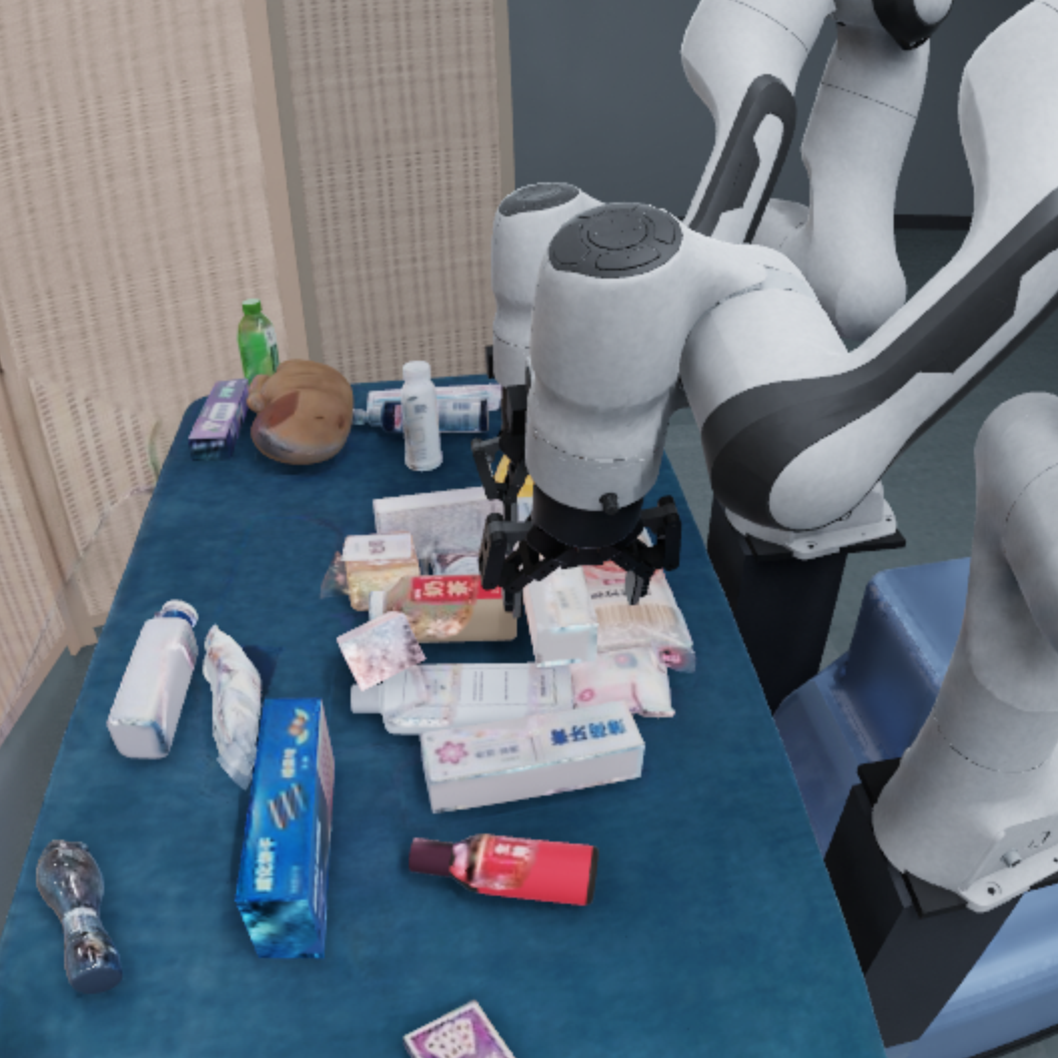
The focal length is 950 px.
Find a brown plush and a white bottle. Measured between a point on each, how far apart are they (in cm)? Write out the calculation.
Brown plush: at (309, 401), depth ~ 128.6 cm
White bottle: at (155, 684), depth ~ 88.9 cm
Gap in the image plane ~ 33.3 cm
Depth gap = 128.6 - 88.9 = 39.7 cm
Distance = sqrt(gap in the image plane**2 + depth gap**2) = sqrt(33.3**2 + 39.7**2) = 51.8 cm
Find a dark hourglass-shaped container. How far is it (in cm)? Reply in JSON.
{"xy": [83, 894], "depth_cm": 70.3}
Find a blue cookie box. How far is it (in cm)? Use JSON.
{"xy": [267, 898], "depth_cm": 64.7}
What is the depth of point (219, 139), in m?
1.68
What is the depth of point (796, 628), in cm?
116.6
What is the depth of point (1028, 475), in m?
0.55
